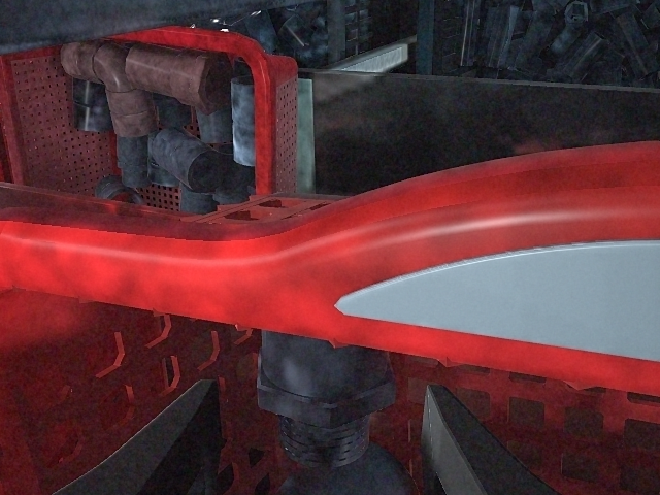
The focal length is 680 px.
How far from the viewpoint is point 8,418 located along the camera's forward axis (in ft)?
0.356

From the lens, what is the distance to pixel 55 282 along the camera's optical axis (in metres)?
0.084

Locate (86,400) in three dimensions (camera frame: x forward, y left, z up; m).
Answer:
(0.121, 0.043, -0.027)

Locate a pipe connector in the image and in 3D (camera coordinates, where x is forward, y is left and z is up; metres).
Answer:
(211, 85), at (0.589, 0.102, 0.141)

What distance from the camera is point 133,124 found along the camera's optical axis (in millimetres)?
612

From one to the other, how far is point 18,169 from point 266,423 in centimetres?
55.9

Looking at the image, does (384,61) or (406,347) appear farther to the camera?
(384,61)

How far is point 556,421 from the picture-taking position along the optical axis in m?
0.147

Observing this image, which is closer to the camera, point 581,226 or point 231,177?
point 581,226

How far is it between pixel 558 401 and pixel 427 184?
0.330ft

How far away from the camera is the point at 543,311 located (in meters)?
0.057

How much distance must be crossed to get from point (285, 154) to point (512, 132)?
0.619 ft

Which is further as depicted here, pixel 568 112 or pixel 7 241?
pixel 568 112

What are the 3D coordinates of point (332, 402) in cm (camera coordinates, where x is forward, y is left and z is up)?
(13.6, -0.1, -3.1)

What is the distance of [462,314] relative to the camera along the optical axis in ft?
0.197

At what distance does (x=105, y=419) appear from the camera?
160mm

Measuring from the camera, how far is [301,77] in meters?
0.602
